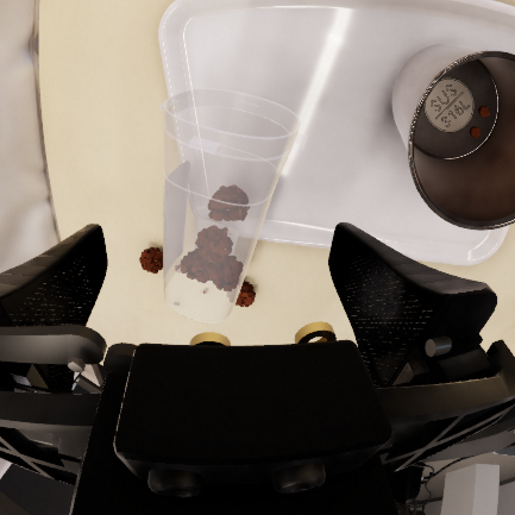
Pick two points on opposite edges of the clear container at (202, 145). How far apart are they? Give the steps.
Actual span ≈ 15.5 cm
Edges: (233, 90), (237, 298)
Span in pixels = √((237 − 233)² + (298 − 90)²) = 208 px
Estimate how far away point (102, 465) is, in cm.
2.4
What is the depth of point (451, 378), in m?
0.055
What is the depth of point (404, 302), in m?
0.073
